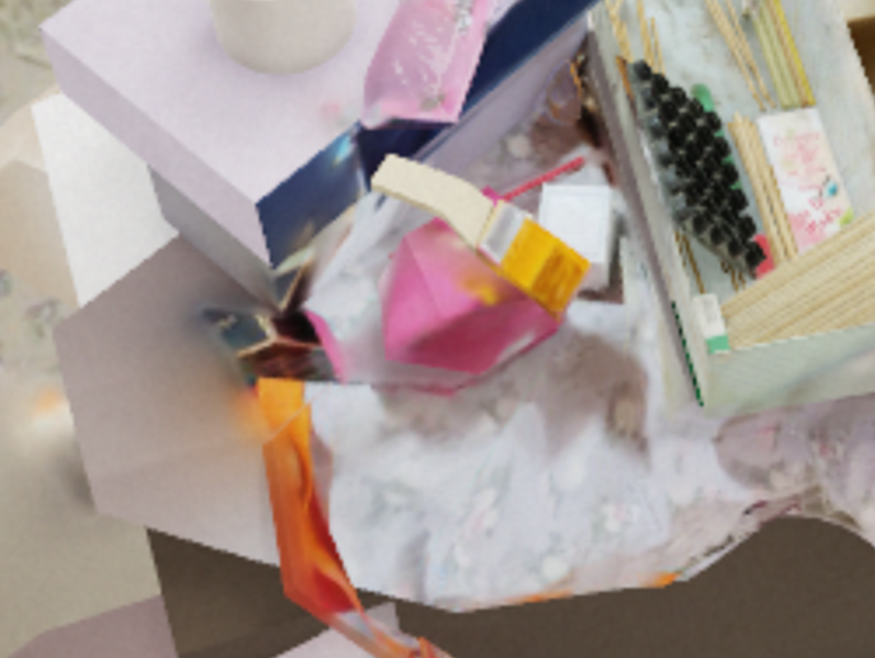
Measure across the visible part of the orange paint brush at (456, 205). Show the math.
Real size ≈ 13.7 cm
Edges: (388, 156), (576, 292)
Apparent size = sqrt((576 - 388)^2 + (292 - 156)^2) = 232 px
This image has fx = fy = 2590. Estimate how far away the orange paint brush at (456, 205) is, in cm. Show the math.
Depth = focal length * real size / apparent size = 2590 * 13.7 / 232 = 152.9 cm
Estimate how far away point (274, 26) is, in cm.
152.2
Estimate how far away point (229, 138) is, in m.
1.533
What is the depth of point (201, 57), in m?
1.569
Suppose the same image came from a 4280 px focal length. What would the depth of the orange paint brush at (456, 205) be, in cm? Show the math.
Depth = focal length * real size / apparent size = 4280 * 13.7 / 232 = 252.7 cm
